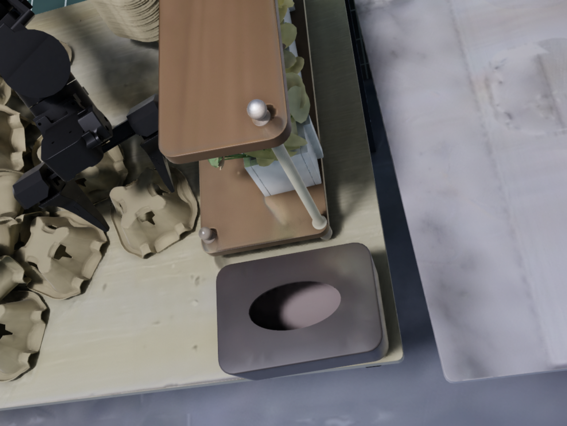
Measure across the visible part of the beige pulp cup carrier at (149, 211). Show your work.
Real span ~ 11.0 cm
Endpoints: (114, 228), (192, 192)
Span in the image = sqrt((192 - 114)**2 + (228 - 192)**2) = 86 px
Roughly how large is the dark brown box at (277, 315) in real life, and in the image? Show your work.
Real span ~ 16.1 cm
Endpoints: (217, 325), (381, 299)
Span in the image = sqrt((381 - 217)**2 + (325 - 299)**2) = 166 px
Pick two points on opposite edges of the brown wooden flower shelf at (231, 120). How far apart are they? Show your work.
Real span ~ 10.3 cm
Endpoints: (158, 132), (290, 112)
Span in the image = sqrt((290 - 158)**2 + (132 - 112)**2) = 134 px
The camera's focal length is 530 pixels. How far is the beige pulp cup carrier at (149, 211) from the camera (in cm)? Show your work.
Distance from the camera = focal length * real span / span in the image = 530 * 11.0 / 86 = 67.8 cm
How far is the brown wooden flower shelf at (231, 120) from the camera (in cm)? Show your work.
Distance from the camera = focal length * real span / span in the image = 530 * 10.3 / 134 = 40.7 cm
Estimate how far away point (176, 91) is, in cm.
41.5
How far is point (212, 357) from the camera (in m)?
0.583
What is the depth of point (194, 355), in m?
0.588
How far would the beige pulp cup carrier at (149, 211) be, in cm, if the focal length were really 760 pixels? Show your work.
Distance from the camera = focal length * real span / span in the image = 760 * 11.0 / 86 = 97.2 cm
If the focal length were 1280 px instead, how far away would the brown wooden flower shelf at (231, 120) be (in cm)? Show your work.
Distance from the camera = focal length * real span / span in the image = 1280 * 10.3 / 134 = 98.4 cm
